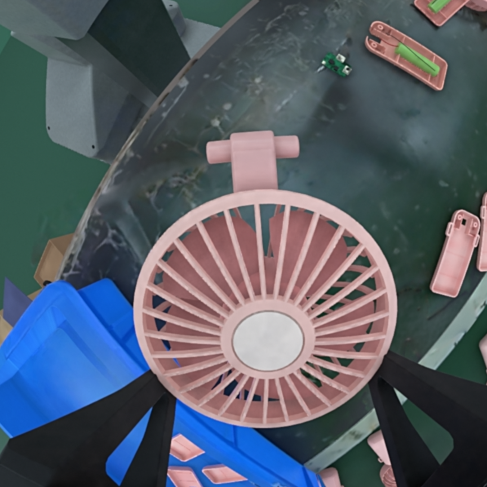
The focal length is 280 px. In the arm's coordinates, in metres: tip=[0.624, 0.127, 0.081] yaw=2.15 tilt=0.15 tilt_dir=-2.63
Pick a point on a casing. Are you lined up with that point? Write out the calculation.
Casing: at (447, 12)
Where the gripper would land: (261, 269)
Gap right in the picture ≈ 0.227 m
Gap up in the picture ≈ 0.290 m
Picture right, in the arm's axes = (cos(yaw), sin(yaw)) = (cos(2.15), sin(2.15)) = (-0.547, 0.837)
Picture up, in the arm's axes = (-sin(yaw), cos(yaw)) = (-0.837, -0.547)
Move = gap right × picture right + gap up × picture up = 0.227 × (-0.547, 0.837) + 0.290 × (-0.837, -0.547) = (-0.367, 0.031) m
Goal = tip + move = (0.624, 0.127) + (-0.367, 0.031) = (0.257, 0.158) m
Distance to move = √((-0.367)² + 0.031²) = 0.368 m
Lined up (within 0.02 m)? 0.368 ≥ 0.02, so no
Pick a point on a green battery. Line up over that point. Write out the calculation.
Green battery: at (434, 3)
Where the gripper would land: (261, 269)
Gap right in the picture ≈ 0.204 m
Gap up in the picture ≈ 0.291 m
Picture right, in the arm's axes = (cos(yaw), sin(yaw)) = (cos(2.15), sin(2.15)) = (-0.547, 0.837)
Picture up, in the arm's axes = (-sin(yaw), cos(yaw)) = (-0.837, -0.547)
Move = gap right × picture right + gap up × picture up = 0.204 × (-0.547, 0.837) + 0.291 × (-0.837, -0.547) = (-0.355, 0.012) m
Goal = tip + move = (0.624, 0.127) + (-0.355, 0.012) = (0.269, 0.139) m
Distance to move = √((-0.355)² + 0.012²) = 0.355 m
Lined up before moving (within 0.02 m)? 0.355 ≥ 0.02, so no
